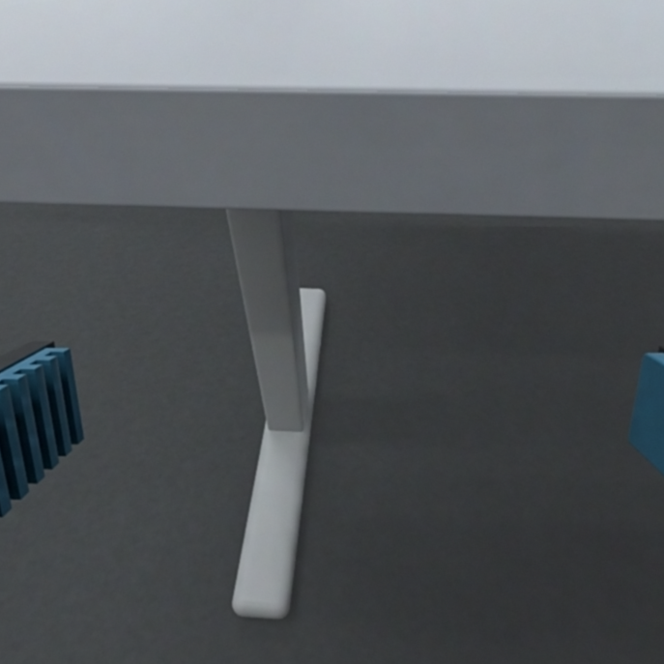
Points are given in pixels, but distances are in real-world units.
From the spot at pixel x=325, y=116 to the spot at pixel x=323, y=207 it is 1.9 cm.
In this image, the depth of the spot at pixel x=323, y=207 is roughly 10.9 cm.
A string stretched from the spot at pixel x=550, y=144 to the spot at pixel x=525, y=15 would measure 4.0 cm.
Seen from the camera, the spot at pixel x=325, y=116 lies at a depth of 9.6 cm.
